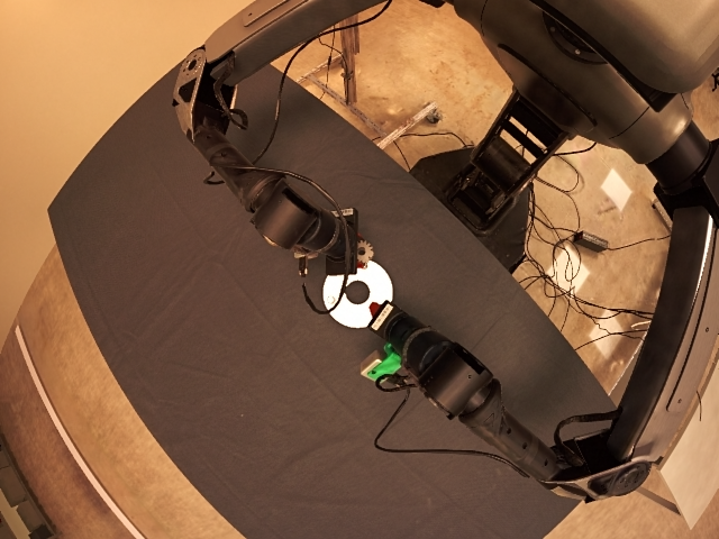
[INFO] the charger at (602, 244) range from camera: 1.42 m
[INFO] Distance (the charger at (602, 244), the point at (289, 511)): 1.91 m
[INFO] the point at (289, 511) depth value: 0.55 m
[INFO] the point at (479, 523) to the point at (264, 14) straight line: 1.03 m
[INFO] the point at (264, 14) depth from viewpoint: 0.30 m
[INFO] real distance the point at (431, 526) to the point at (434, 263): 0.60 m
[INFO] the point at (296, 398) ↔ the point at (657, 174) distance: 0.70 m
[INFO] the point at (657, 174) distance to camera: 0.23 m
